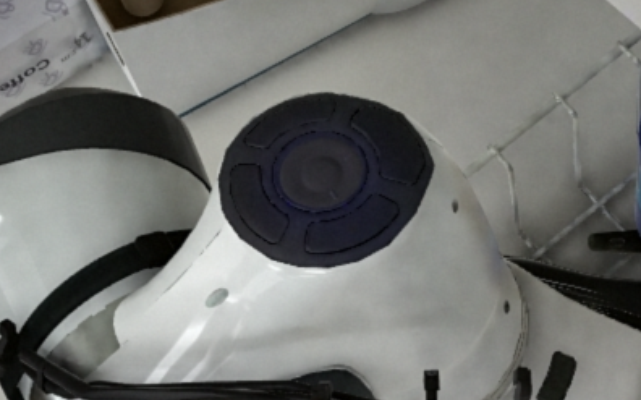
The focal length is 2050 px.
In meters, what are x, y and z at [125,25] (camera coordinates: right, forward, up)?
(-0.118, 1.243, 0.106)

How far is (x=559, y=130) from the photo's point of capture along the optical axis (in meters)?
1.18

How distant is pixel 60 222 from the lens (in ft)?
2.40

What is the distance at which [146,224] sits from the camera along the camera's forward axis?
73.1cm

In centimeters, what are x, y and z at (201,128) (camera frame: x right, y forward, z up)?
(-7.0, 121.2, 4.2)

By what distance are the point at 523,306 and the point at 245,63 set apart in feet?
1.46

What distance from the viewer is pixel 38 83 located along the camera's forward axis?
1221 millimetres

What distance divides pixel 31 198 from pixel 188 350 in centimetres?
9.4

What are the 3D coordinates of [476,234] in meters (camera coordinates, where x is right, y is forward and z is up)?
(0.054, 0.707, -0.012)

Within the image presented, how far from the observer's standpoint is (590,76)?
3.567 feet

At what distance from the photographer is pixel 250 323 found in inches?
26.78

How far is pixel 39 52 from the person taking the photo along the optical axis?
3.936ft

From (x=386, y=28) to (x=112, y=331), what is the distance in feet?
1.80

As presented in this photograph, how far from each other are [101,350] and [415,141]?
13.0cm

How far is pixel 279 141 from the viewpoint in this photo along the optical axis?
2.247ft

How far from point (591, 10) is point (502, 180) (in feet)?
0.40

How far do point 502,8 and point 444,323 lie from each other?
0.54 meters

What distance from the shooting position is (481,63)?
3.955ft
